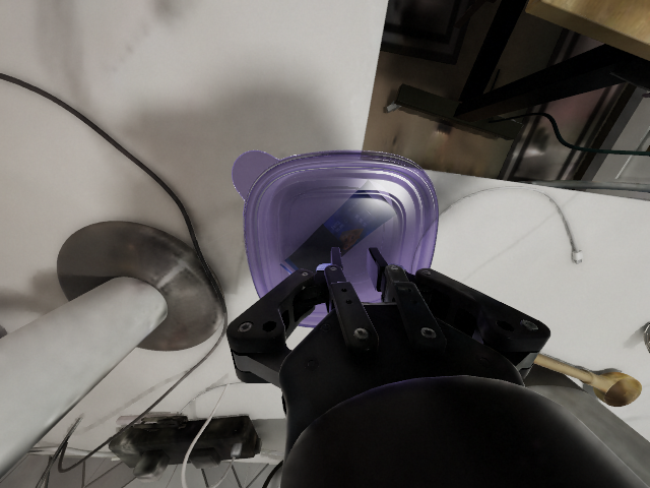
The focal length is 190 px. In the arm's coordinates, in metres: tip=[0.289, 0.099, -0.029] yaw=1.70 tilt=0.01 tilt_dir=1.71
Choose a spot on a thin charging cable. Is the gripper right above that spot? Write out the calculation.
Thin charging cable: at (579, 257)
Going straight down, the gripper lands at: (351, 253)
Gap right in the picture ≈ 0.294 m
Gap up in the picture ≈ -0.030 m
Picture right, in the arm's axes = (cos(yaw), sin(yaw)) = (cos(1.70), sin(1.70)) = (-0.129, 0.992)
Picture up, in the arm's axes = (-sin(yaw), cos(yaw)) = (-0.992, -0.129)
Move = gap right × picture right + gap up × picture up = 0.294 × (-0.129, 0.992) + (-0.030) × (-0.992, -0.129) = (-0.008, 0.296) m
Goal = tip + move = (0.289, 0.099) + (-0.008, 0.296) = (0.281, 0.395) m
Length of the move = √((-0.008)² + 0.296²) = 0.296 m
Lined up (within 0.02 m)? 0.296 ≥ 0.02, so no
